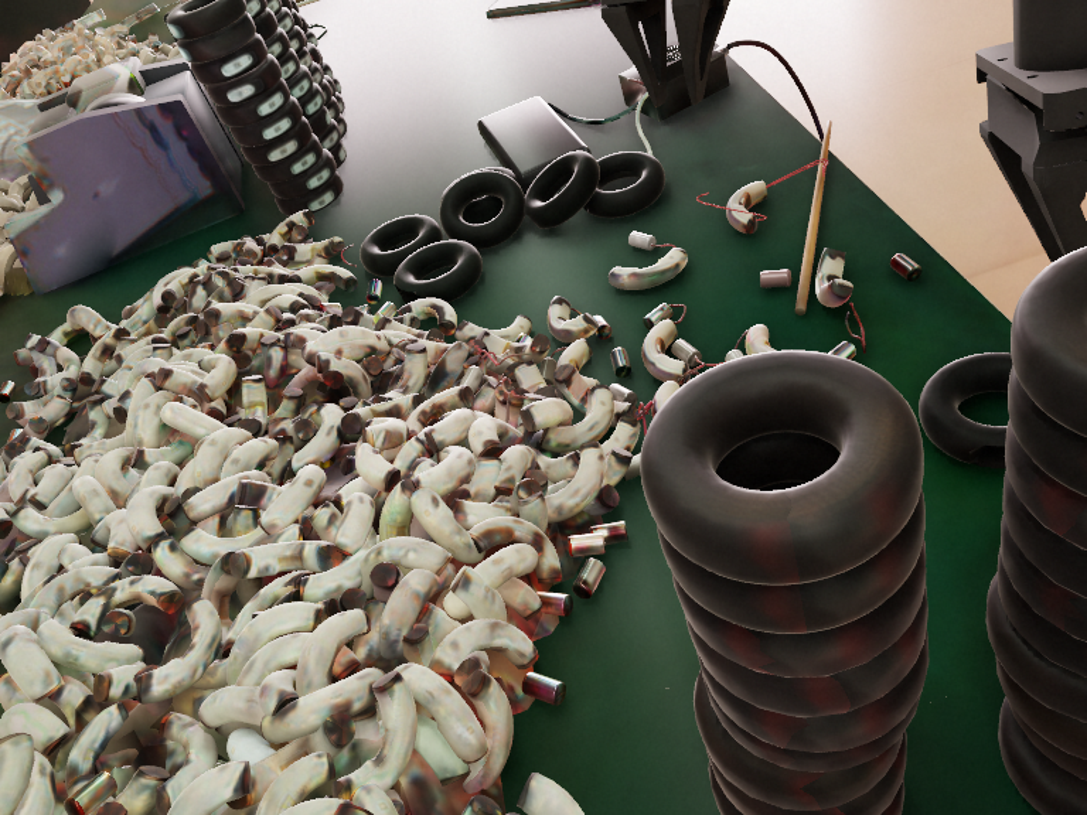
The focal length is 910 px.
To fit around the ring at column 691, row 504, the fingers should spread 6.7 cm.
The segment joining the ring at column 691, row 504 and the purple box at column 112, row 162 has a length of 85.7 cm.
